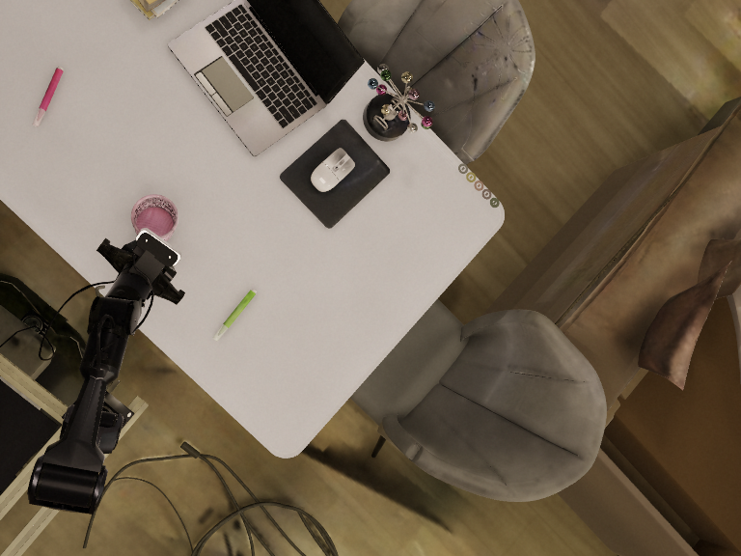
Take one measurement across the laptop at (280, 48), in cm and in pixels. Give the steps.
True span: about 31.3 cm
Opposite edges: (210, 102), (328, 13)
Span in pixels = sqrt((328 - 210)^2 + (102 - 13)^2) = 148 px
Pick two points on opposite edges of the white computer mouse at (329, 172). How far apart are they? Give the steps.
True span: about 10.5 cm
Opposite edges: (315, 187), (348, 154)
Span in pixels = sqrt((348 - 315)^2 + (187 - 154)^2) = 47 px
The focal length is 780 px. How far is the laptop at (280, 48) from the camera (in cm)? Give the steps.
Depth = focal length * true span / span in pixels = 780 * 31.3 / 148 = 165.0 cm
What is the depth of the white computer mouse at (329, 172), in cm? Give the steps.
Depth = focal length * true span / span in pixels = 780 * 10.5 / 47 = 174.3 cm
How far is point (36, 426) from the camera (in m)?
1.509
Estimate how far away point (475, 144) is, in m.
1.775
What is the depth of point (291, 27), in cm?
161.8
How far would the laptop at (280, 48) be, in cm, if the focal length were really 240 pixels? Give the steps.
Depth = focal length * true span / span in pixels = 240 * 31.3 / 148 = 50.8 cm
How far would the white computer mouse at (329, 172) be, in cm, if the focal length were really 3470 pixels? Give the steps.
Depth = focal length * true span / span in pixels = 3470 * 10.5 / 47 = 775.2 cm
